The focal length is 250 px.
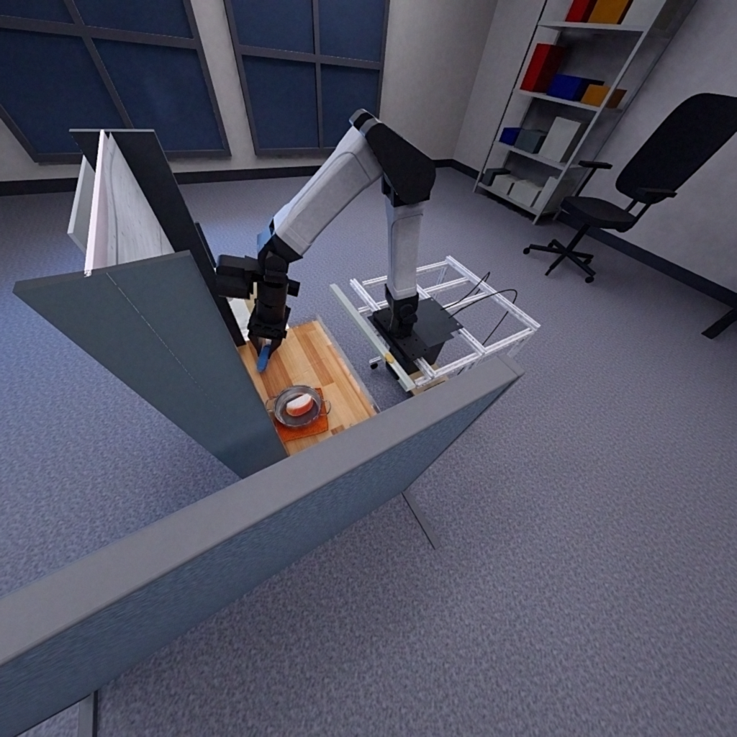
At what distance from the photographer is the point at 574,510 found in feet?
3.44

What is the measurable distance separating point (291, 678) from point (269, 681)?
0.193 ft

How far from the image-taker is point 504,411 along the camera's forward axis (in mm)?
1313

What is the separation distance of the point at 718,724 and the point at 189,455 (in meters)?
1.93

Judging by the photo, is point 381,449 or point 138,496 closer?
point 381,449

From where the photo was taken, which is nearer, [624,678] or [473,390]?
[473,390]

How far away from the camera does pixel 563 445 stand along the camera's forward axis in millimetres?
1227

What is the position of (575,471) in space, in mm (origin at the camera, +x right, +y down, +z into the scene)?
(960, 476, 1153)

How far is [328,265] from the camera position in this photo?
1.98 meters

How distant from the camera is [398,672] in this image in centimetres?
73.1

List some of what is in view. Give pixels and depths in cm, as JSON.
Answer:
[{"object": "silver metal pot", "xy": [278, 404], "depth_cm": 53.1}]

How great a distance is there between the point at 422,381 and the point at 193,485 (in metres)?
0.98

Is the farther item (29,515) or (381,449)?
(29,515)

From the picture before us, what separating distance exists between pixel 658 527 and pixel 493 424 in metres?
0.73

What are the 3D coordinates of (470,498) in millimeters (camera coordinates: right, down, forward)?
(425, 543, 1038)

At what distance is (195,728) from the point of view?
2.102 ft

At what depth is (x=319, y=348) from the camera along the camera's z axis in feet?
2.18

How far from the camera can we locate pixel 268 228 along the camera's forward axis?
0.42 m
